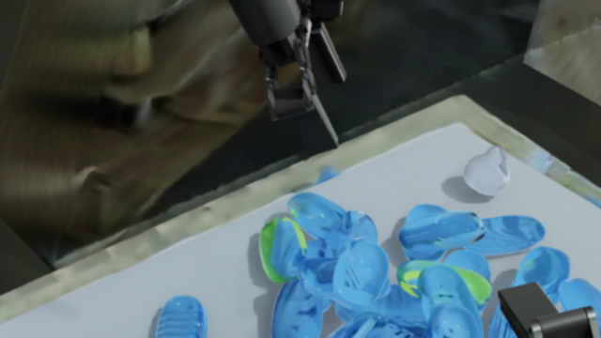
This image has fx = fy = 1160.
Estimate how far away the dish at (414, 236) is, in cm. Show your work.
Actual size ≈ 11.0 cm
Edge pixels: (398, 238), (483, 224)
Apparent size = √((483 - 398)² + (238 - 224)²) = 86 px
Depth = focal length × actual size / apparent size = 1160 × 11.0 / 86 = 148.4 cm
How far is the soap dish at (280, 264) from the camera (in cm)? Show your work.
Actual size ≈ 5.9 cm
Edge pixels: (260, 255), (306, 242)
Apparent size = √((306 - 260)² + (255 - 242)²) = 48 px
Depth = focal length × actual size / apparent size = 1160 × 5.9 / 48 = 142.6 cm
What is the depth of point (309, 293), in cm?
134.1
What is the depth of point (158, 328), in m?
1.322
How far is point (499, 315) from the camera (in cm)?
131.0
